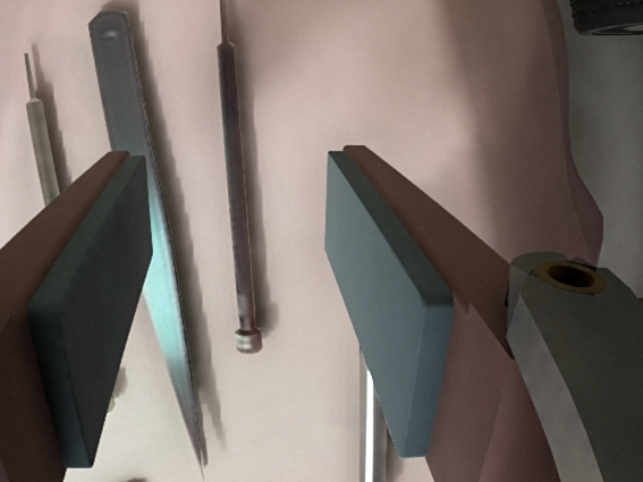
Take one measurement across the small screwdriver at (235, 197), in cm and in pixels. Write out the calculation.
Physical span ≈ 7.3 cm
Endpoints: (221, 34), (250, 354)
Span in the image = √((250 - 221)² + (354 - 34)²) = 321 px
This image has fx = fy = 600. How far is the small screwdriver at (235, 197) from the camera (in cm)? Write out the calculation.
Distance = focal length × physical span / span in the image = 600 × 7.3 / 321 = 13.6 cm
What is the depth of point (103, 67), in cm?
12.1
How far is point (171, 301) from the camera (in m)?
0.14
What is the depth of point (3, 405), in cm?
4.4
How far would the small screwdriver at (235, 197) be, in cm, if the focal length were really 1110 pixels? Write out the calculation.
Distance = focal length × physical span / span in the image = 1110 × 7.3 / 321 = 25.2 cm
